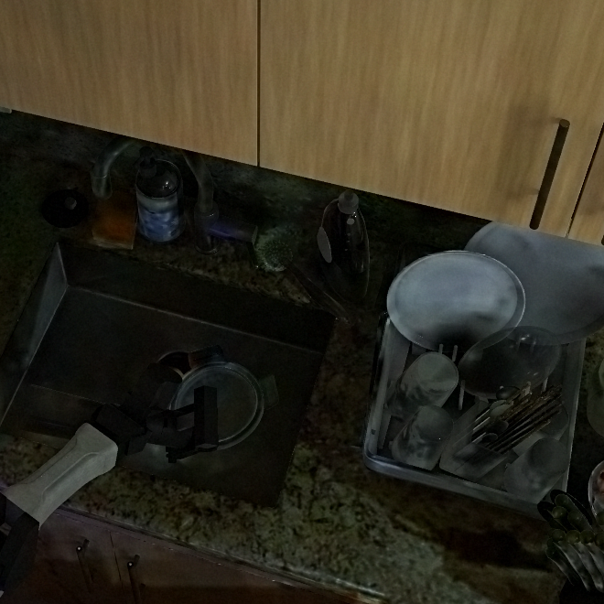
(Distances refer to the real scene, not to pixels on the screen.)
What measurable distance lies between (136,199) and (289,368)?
40.7 centimetres

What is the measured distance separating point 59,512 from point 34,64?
82.2 cm

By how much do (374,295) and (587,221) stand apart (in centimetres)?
69.4

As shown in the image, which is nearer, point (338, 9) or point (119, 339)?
point (338, 9)

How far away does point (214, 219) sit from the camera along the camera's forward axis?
2313 mm

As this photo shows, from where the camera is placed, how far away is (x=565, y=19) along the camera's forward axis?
143.2cm

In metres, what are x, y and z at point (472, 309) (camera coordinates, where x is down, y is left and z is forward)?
(0.013, -0.277, 2.203)

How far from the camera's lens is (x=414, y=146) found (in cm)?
167.0

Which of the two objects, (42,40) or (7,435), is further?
(7,435)

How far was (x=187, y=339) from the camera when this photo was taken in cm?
246.6

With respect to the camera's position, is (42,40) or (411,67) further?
(42,40)

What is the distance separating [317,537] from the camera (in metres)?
2.112

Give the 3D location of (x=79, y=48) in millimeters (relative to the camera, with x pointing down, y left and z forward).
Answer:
(-315, 277, 1683)

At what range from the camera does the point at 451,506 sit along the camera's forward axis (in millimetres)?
2146

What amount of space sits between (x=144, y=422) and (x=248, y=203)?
544 mm

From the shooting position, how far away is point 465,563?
6.881ft

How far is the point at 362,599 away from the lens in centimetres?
208.2
